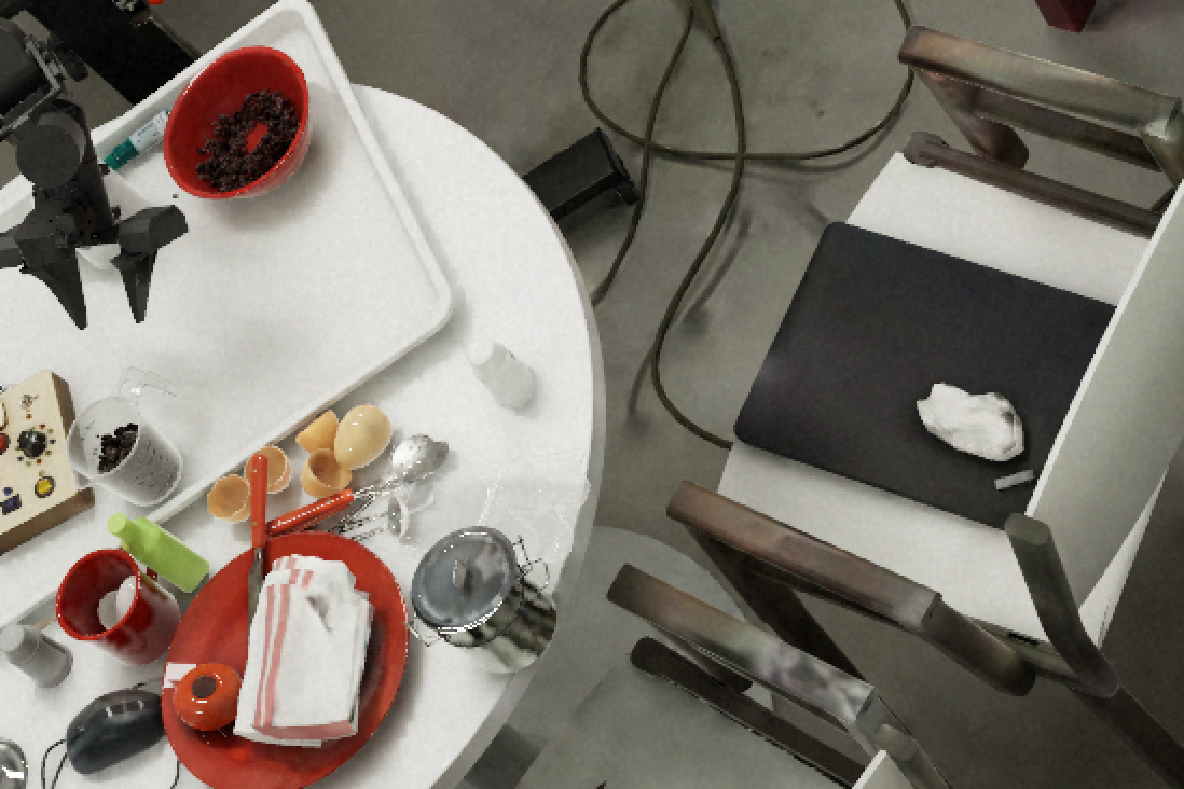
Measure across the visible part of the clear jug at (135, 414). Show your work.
Actual size ≈ 11.8 cm
Endpoints: (114, 493), (147, 371)
Size in the image = √((147 − 114)² + (493 − 371)²) = 126 px
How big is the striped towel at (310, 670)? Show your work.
Actual size ≈ 16.5 cm
Endpoints: (305, 741), (319, 558)
Size in the image = √((319 − 305)² + (741 − 558)²) = 184 px
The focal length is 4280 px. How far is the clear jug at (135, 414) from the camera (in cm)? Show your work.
Distance = focal length × actual size ÷ size in the image = 4280 × 11.8 ÷ 126 = 400.8 cm
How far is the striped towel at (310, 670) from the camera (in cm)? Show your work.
Distance = focal length × actual size ÷ size in the image = 4280 × 16.5 ÷ 184 = 383.8 cm
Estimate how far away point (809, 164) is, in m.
4.77
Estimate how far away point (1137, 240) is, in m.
4.07
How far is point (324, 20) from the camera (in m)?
5.18
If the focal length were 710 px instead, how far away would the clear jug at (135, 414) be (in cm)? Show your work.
Distance = focal length × actual size ÷ size in the image = 710 × 11.8 ÷ 126 = 66.5 cm
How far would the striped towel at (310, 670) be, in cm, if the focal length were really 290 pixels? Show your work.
Distance = focal length × actual size ÷ size in the image = 290 × 16.5 ÷ 184 = 26.0 cm
